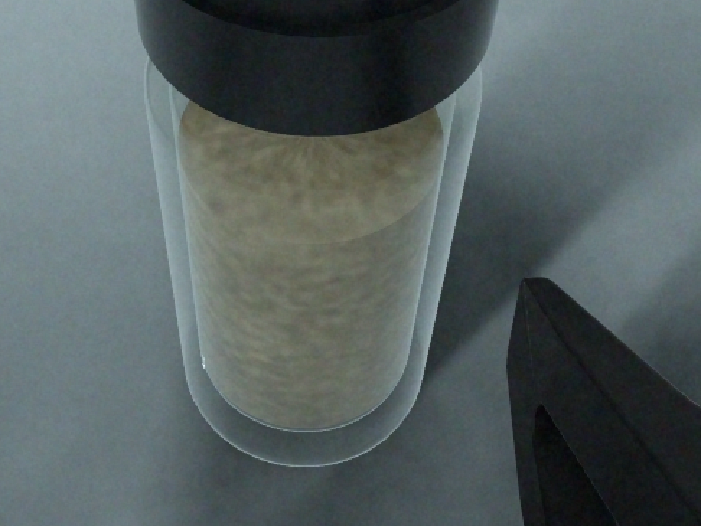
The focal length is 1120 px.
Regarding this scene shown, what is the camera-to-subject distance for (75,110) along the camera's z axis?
0.21m

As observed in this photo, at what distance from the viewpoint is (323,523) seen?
16.8 centimetres

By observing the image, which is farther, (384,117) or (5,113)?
(5,113)

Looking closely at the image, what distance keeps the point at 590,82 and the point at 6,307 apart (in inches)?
4.67

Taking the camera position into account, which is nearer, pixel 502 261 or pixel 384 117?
pixel 384 117

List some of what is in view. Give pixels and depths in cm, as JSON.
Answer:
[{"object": "seasoning shaker bottle", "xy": [257, 134], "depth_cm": 11.3}]

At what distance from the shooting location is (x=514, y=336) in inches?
5.17

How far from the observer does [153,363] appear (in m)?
0.18

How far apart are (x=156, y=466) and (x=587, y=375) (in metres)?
0.09

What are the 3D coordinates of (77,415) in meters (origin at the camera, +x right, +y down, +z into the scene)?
(-0.043, 0.024, 0.176)

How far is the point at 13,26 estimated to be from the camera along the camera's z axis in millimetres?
225

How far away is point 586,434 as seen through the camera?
0.10 m

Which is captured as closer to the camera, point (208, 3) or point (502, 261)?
point (208, 3)

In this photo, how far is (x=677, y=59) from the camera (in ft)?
0.74

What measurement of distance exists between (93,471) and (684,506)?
110mm

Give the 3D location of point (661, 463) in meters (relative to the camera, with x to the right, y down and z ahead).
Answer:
(0.024, 0.015, 0.087)

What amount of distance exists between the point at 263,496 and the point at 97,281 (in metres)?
0.05

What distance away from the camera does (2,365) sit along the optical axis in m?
0.18
